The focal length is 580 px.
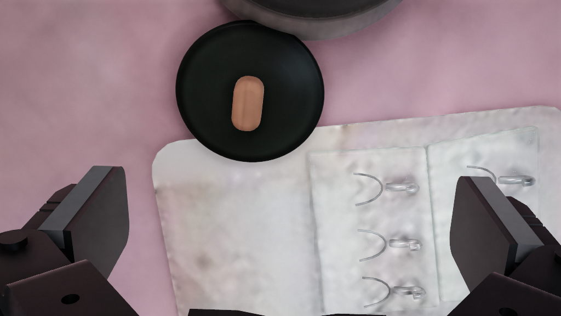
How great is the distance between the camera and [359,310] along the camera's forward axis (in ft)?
0.854

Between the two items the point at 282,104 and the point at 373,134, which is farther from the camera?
the point at 373,134

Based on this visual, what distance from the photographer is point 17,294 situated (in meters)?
0.082

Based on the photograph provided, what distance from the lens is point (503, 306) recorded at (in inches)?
3.23

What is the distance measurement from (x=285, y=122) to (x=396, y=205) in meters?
0.062

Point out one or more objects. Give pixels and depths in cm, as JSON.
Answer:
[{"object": "black lid", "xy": [247, 83], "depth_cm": 21.6}]

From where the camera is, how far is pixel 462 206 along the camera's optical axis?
0.465 feet

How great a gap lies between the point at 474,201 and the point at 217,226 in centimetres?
14.7

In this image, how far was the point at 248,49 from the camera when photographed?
0.221m

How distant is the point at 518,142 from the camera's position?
24.5 centimetres

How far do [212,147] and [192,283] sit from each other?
67mm

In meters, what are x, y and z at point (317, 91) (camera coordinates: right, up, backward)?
(0.015, 0.026, -0.229)

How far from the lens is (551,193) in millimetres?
253

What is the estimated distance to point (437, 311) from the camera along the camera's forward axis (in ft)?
0.868

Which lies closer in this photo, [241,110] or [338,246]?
[241,110]

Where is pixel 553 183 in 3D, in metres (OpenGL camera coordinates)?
(0.119, -0.011, -0.253)

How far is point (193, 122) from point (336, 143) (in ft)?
0.203

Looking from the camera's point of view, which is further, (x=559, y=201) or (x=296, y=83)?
(x=559, y=201)
